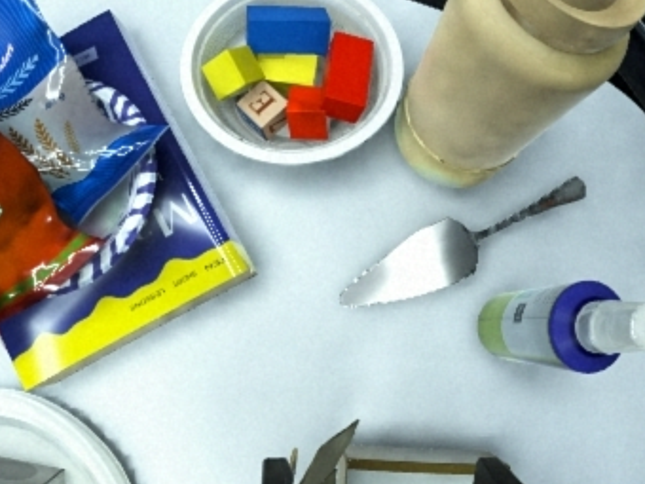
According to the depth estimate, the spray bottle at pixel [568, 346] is 26.9 cm from the camera.
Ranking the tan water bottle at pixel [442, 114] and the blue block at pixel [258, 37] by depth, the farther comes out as the blue block.
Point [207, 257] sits 36.3 cm from the camera.
